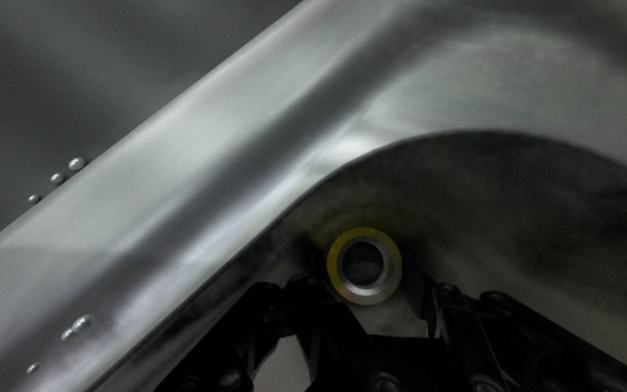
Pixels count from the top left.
Pixel (461, 252) — depth? Report lengths in cm. Round it. Answer in a sentence.
Answer:
Pixel (461, 252) lies at roughly 14 cm from the camera.
The yellow tape roll located at (380, 286) — depth? Report lengths in cm. Round it. Answer in a sentence.
Answer:
The yellow tape roll located at (380, 286) lies at roughly 15 cm from the camera.
Pixel (438, 260) — depth? Report lengths in cm. Round it. Answer in a sentence.
Answer:
Pixel (438, 260) lies at roughly 15 cm from the camera.
Pixel (270, 319) — depth? Report lengths in cm. Round it. Answer in a sentence.
Answer:
Pixel (270, 319) lies at roughly 11 cm from the camera.
Pixel (620, 330) — depth? Report lengths in cm. Round it. Answer in a sentence.
Answer:
Pixel (620, 330) lies at roughly 8 cm from the camera.
